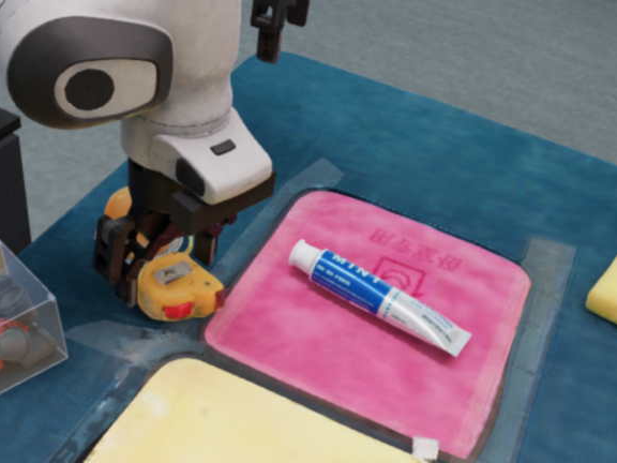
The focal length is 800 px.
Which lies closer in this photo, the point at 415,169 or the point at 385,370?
the point at 385,370

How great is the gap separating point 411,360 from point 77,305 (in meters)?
0.327

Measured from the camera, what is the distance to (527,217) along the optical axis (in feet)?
3.221

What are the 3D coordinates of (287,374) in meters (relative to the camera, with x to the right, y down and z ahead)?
(-0.019, 0.133, 0.746)

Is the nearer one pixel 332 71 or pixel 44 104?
pixel 44 104

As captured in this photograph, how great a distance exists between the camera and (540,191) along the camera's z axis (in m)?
1.026

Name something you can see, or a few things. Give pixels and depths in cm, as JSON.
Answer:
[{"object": "yellow mat", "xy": [174, 421], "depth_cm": 69.0}, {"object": "orange tape measure", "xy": [171, 277], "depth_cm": 76.7}, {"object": "toothpaste tube", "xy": [393, 300], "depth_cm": 78.9}]

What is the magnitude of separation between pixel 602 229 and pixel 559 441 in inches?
13.46

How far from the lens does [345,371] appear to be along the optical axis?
75.8 cm

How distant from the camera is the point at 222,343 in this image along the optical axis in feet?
2.499

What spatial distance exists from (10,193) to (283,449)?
0.520 meters

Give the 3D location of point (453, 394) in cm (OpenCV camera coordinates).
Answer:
(13.6, 15.3, 75.3)

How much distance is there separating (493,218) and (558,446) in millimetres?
321

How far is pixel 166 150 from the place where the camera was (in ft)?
2.029

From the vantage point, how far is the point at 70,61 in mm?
518

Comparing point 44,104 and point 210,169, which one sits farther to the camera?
point 210,169

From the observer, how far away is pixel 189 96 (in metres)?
0.601

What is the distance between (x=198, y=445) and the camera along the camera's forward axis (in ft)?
2.218
